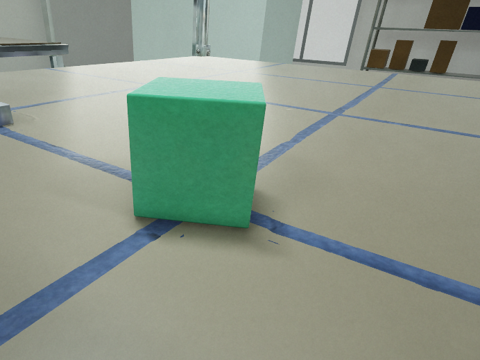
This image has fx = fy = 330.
### Could you tell me the width of the green cube (meters)? Just the number.
0.049

### what is distance of the green cube to the camera
Report lengths in meters. Just the number.
0.121

